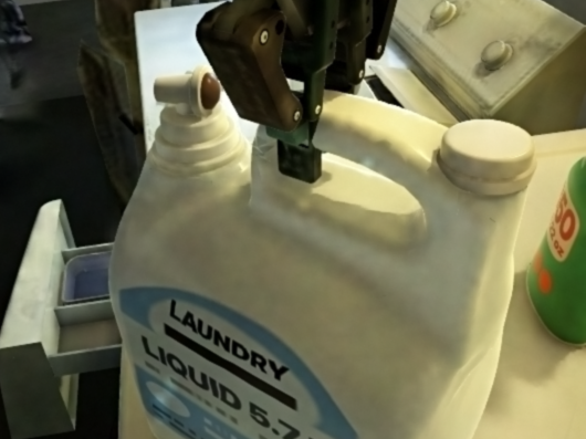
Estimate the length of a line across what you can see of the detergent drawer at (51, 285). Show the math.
Real span ≈ 24.9 cm
Edge pixels: (44, 204), (65, 432)
Span in pixels = sqrt((65 - 44)^2 + (432 - 204)^2) = 229 px
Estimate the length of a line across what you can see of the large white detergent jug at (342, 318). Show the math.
Real span ≈ 21.7 cm
Edge pixels: (109, 268), (499, 353)
Span in pixels = sqrt((499 - 109)^2 + (353 - 268)^2) = 399 px
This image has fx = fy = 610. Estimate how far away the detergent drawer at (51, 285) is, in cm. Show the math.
Distance = focal length * real span / span in pixels = 610 * 24.9 / 229 = 66.3 cm
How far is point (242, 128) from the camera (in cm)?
99.0
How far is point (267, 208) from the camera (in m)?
0.320
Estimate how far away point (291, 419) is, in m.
0.308
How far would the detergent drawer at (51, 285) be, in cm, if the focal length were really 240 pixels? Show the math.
Distance = focal length * real span / span in pixels = 240 * 24.9 / 229 = 26.1 cm
